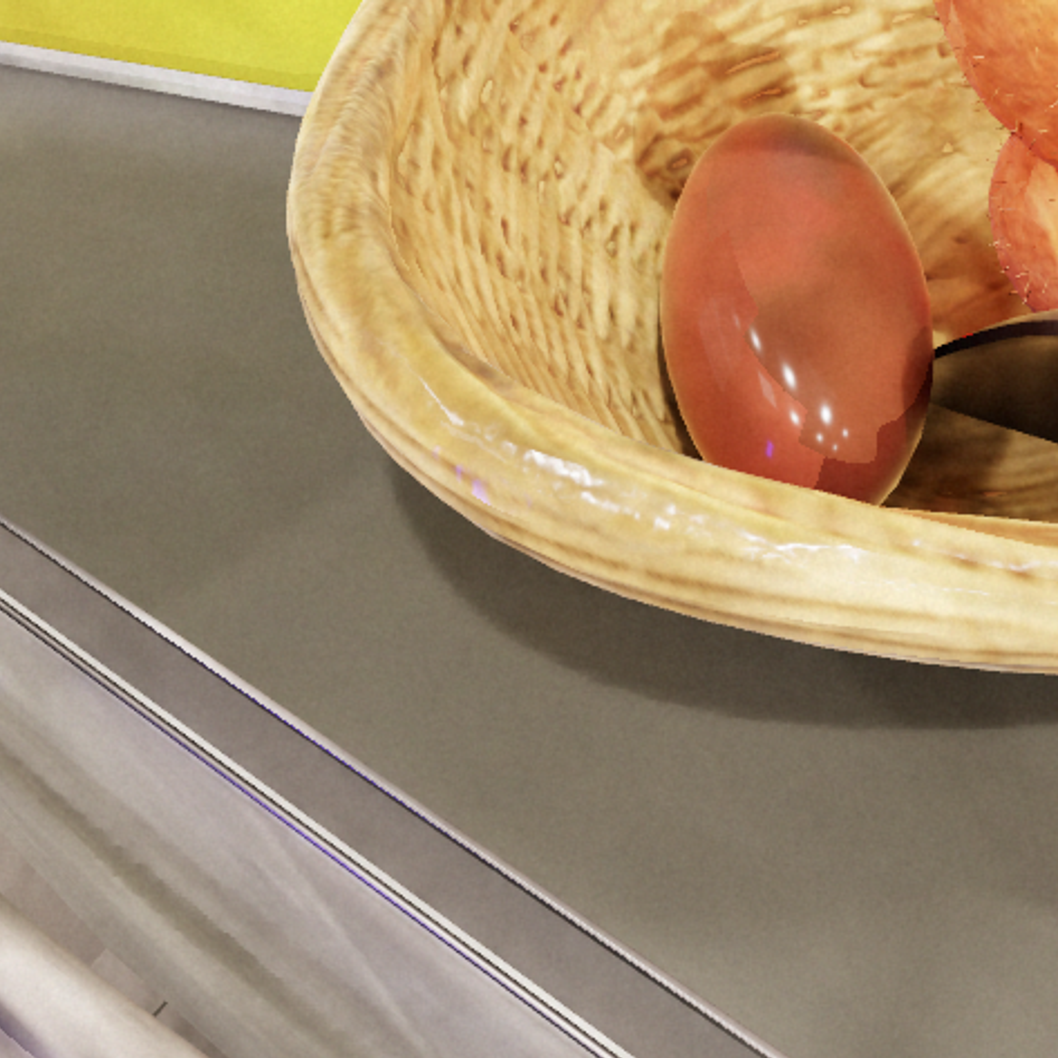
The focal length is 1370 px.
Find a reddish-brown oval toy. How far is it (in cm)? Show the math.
Pixel: (799, 291)
Edge pixels: (662, 267), (932, 334)
Apparent size = sqrt((932 - 662)^2 + (334 - 267)^2) = 278 px
Physical size: about 3.7 cm
Distance = focal length * physical size / apparent size = 1370 * 3.7 / 278 = 18.2 cm
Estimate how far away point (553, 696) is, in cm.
18.2
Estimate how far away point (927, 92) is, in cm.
23.5
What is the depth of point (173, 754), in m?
0.244
